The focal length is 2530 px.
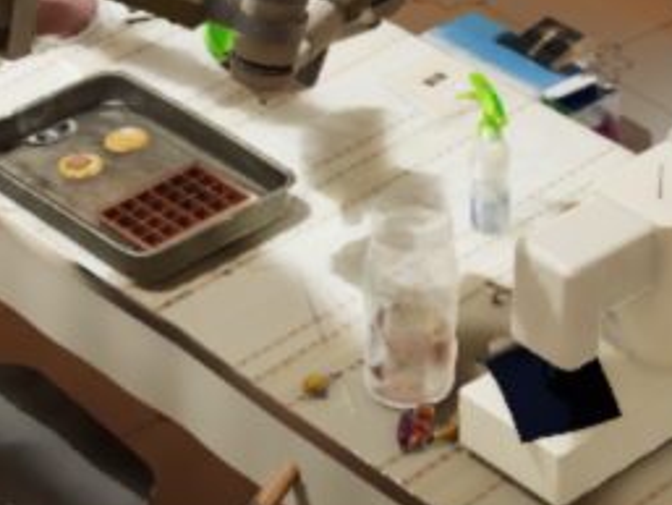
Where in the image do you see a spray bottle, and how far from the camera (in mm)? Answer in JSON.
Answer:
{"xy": [498, 168], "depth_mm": 3352}

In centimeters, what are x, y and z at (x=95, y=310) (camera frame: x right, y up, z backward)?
(-32.0, -7.6, -338.3)

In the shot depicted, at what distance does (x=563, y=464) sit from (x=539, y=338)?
0.15 meters

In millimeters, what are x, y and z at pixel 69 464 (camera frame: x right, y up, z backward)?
(-379, -301, -3620)

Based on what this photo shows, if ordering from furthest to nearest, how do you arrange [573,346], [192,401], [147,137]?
1. [147,137]
2. [192,401]
3. [573,346]

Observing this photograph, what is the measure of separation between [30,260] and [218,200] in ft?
0.88

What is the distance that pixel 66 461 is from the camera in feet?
11.89

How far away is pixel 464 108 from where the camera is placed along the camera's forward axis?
3.67 metres

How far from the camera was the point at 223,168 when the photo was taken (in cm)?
354.8

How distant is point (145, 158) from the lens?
140.66 inches

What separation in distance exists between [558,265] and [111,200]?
2.790 ft

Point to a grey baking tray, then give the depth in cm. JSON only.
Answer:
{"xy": [35, 142], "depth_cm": 360.9}

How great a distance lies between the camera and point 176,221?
11.191 feet

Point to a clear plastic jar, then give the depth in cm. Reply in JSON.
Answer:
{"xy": [409, 362], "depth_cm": 305.7}

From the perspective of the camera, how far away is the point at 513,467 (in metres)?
2.96

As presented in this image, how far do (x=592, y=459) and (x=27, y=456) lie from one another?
1021mm

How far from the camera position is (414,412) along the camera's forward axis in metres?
3.08

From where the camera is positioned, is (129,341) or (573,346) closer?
(573,346)

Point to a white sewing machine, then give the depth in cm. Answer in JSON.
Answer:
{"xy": [665, 296], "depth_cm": 295.6}

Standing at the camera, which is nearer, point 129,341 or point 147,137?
point 129,341

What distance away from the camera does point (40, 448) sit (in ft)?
11.98
